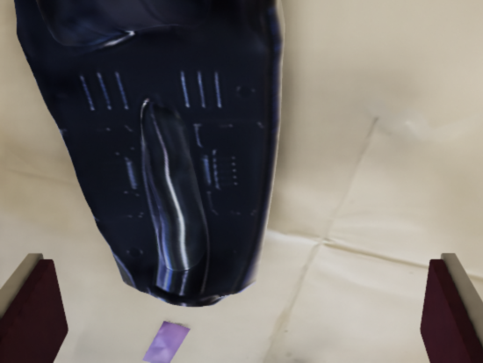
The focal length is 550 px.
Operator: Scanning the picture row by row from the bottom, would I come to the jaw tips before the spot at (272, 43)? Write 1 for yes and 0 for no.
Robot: 1.
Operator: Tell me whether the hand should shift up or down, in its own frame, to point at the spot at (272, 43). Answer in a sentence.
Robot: Shift up.
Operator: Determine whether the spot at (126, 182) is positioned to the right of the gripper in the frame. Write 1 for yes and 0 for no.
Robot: 0
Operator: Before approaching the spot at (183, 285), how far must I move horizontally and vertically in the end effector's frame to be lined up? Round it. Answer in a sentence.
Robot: Go 0.03 meters to the left and 0.06 meters down.
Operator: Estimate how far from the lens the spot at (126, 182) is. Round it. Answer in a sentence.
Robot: It's roughly 0.21 meters from the lens.
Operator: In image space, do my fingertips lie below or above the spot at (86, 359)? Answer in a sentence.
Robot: The fingertips appear above the spot at (86, 359) in the shot.
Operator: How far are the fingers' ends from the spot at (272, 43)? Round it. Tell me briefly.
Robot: Close to 0.08 meters.
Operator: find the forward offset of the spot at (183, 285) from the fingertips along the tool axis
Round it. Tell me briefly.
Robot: Something like 0.07 meters.
